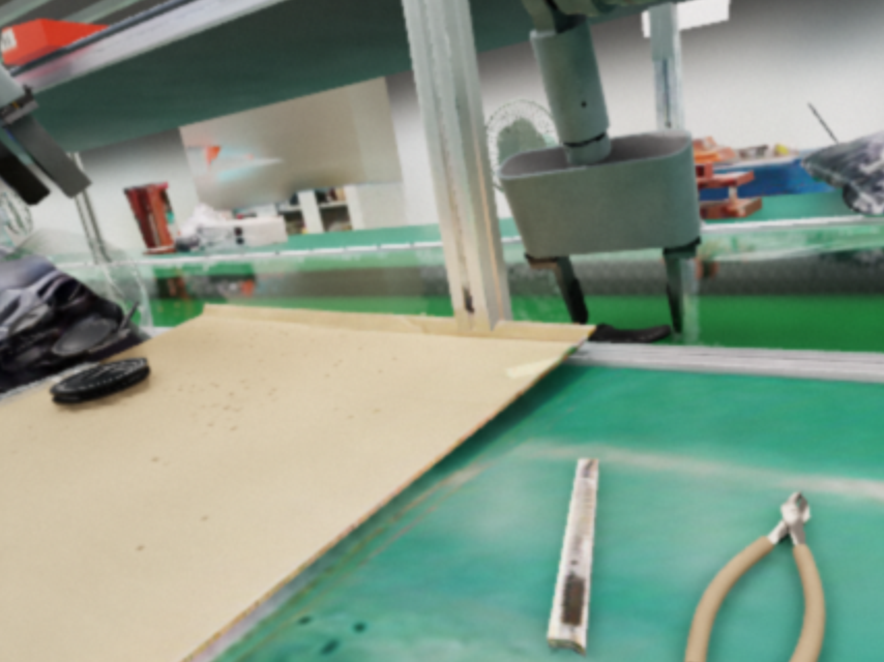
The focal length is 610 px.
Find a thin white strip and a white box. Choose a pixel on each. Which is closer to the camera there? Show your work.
Thin white strip: at (574, 603), depth ≈ 24.7 cm
White box: at (210, 241), depth ≈ 204.3 cm
Depths: 24.7 < 204.3
Closer to the camera: thin white strip
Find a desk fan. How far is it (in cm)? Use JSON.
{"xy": [516, 139], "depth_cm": 146.2}
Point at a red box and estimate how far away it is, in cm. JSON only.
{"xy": [42, 36], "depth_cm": 80.6}
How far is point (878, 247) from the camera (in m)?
0.82
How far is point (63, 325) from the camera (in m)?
0.72
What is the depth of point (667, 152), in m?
0.46
